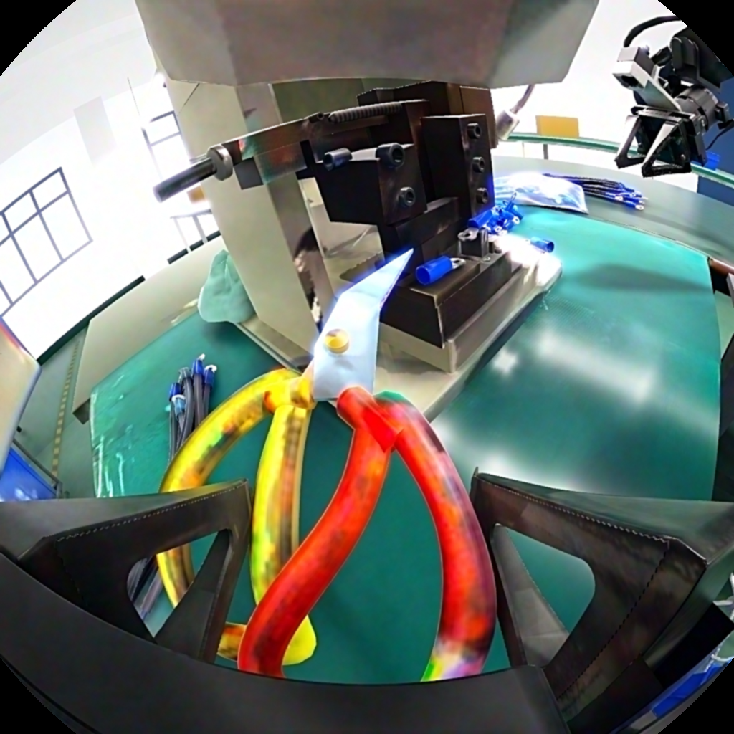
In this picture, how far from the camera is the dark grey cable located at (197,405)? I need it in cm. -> 25.8
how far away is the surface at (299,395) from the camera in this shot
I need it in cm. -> 9.5
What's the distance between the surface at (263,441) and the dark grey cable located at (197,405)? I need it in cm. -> 7.7
